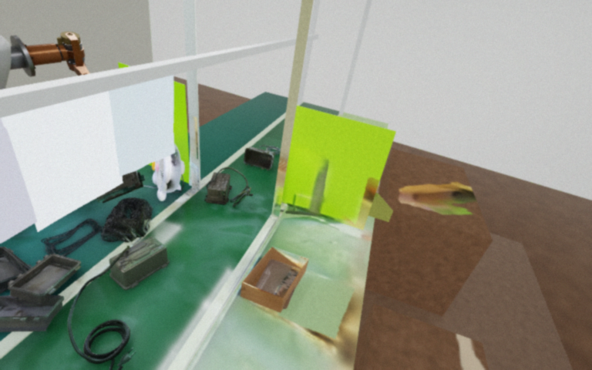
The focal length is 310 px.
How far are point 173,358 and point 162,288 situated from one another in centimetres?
25.3

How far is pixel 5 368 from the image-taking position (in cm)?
77.8

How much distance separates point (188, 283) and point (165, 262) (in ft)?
0.418

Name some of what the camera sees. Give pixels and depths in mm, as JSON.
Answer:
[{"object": "housing", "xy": [147, 264], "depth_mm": 1058}]

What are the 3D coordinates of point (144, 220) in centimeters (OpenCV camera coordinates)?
(-62.5, 14.5, 126.5)

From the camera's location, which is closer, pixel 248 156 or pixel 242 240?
pixel 242 240

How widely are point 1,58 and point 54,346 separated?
1.124 meters

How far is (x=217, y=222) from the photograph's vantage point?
54.57 inches

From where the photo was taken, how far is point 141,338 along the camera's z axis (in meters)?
0.897

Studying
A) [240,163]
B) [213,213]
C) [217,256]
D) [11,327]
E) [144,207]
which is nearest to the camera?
[11,327]

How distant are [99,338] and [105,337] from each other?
16mm

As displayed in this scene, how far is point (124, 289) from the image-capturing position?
1.019 metres

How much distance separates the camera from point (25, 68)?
4.484 feet

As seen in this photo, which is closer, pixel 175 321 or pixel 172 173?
pixel 175 321

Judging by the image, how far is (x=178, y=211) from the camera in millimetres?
1404

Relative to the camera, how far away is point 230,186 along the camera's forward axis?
5.344 ft

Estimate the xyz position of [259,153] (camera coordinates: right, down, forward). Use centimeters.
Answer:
(-22.8, -19.5, 191.2)

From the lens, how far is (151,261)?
106.9 centimetres
